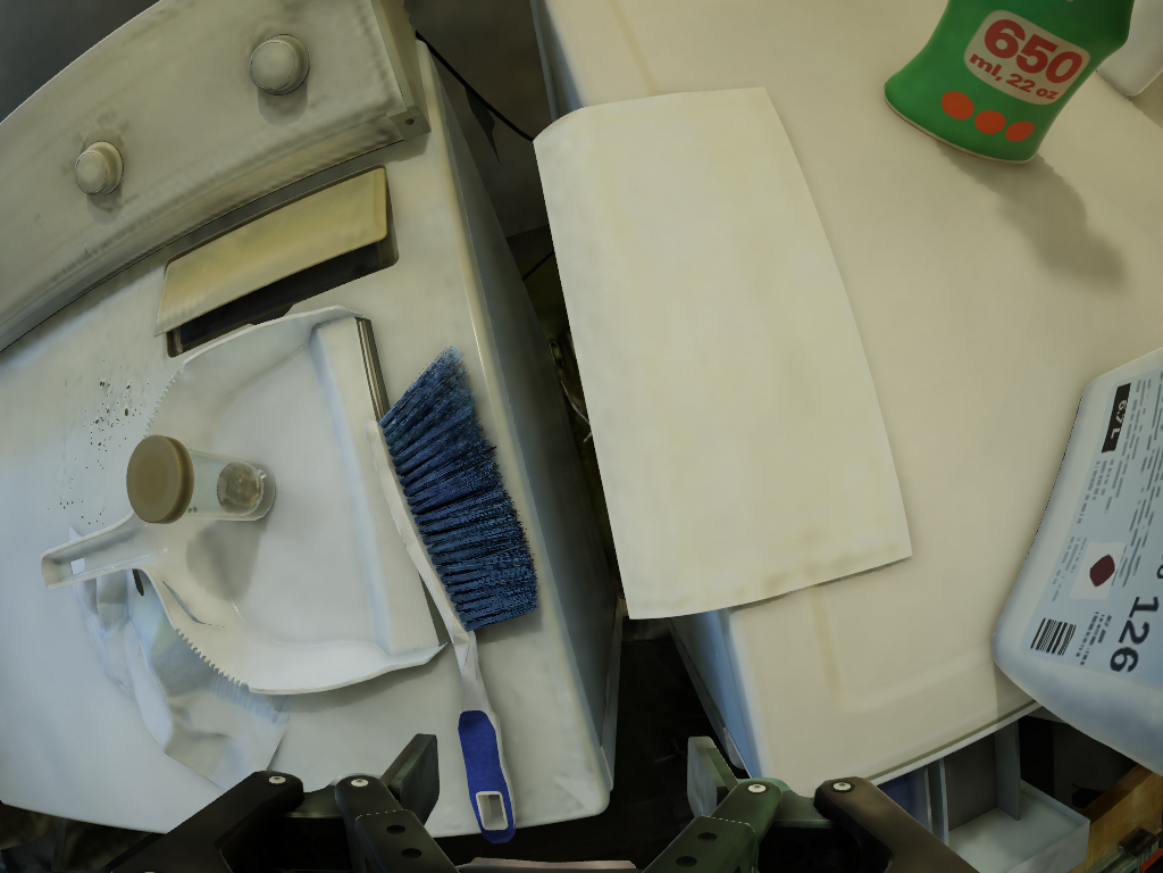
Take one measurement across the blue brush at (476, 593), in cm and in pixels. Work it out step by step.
True size ~ 6.1 cm
Opposite edges: (437, 605), (535, 577)
Apparent size = sqrt((535 - 437)**2 + (605 - 577)**2) = 102 px
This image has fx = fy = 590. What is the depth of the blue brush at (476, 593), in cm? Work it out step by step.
Depth = focal length * true size / apparent size = 590 * 6.1 / 102 = 35.3 cm
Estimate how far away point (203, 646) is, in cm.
33.0
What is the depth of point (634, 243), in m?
0.295
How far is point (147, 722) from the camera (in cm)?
33.6
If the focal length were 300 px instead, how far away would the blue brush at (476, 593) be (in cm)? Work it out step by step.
Depth = focal length * true size / apparent size = 300 * 6.1 / 102 = 17.9 cm
